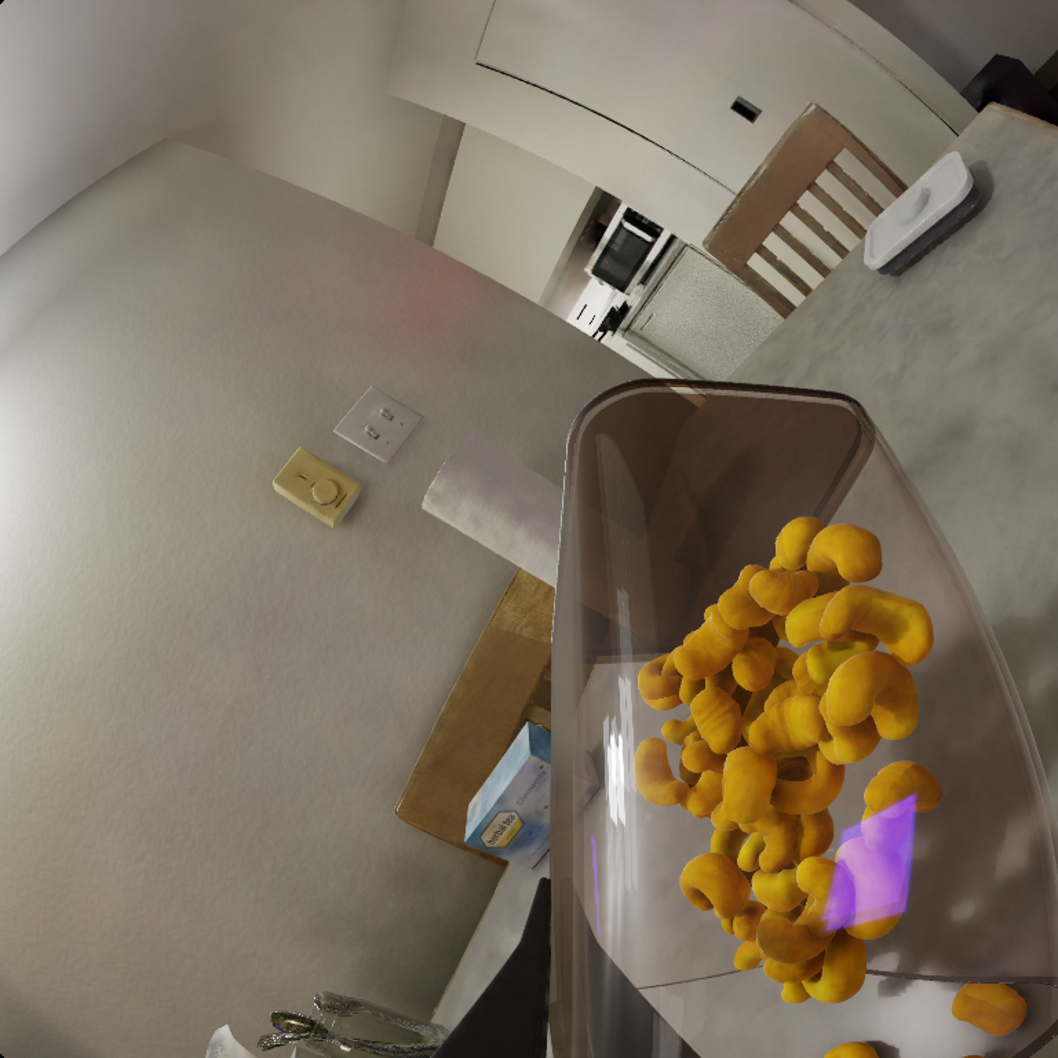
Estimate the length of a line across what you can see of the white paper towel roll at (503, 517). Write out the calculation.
True size ≈ 9.2 cm
Endpoints: (486, 546), (532, 469)
Apparent size = √((532 − 486)² + (546 − 469)²) = 90 px
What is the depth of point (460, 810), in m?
0.574
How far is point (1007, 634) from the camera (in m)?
0.164
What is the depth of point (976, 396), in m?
0.245
